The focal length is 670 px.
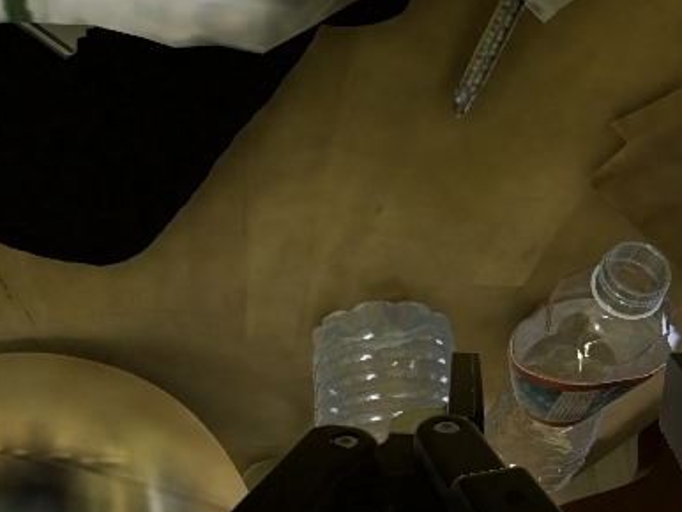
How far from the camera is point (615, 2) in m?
0.16

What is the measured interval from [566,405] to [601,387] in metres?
0.02

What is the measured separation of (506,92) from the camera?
0.625 feet

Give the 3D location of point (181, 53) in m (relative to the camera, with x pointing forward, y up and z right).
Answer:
(0.163, 0.051, -0.042)

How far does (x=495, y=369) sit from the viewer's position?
1.161ft

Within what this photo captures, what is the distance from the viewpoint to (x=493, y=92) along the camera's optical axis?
191mm

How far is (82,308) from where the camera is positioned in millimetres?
284

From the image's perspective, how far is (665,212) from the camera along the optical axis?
23.8cm

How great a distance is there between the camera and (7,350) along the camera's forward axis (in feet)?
1.03

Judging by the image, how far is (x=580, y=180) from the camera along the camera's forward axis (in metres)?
0.23

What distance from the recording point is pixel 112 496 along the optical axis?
24.5 cm

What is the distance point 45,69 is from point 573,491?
0.71 meters

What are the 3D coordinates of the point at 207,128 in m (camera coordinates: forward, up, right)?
(0.185, 0.036, -0.038)

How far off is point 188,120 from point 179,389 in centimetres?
21.0

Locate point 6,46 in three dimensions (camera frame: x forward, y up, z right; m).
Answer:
(0.157, 0.053, -0.090)
